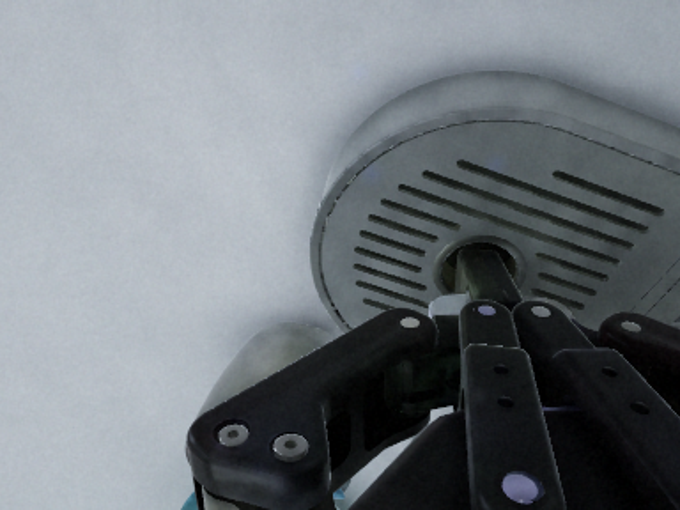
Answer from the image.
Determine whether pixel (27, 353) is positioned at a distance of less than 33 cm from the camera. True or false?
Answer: True.
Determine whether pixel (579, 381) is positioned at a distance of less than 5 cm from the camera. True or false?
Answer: False.
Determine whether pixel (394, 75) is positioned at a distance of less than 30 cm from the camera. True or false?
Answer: True.
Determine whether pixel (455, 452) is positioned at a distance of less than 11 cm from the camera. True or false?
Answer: True.
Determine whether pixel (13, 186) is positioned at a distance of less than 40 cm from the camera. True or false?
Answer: True.
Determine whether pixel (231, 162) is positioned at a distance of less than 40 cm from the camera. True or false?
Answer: True.
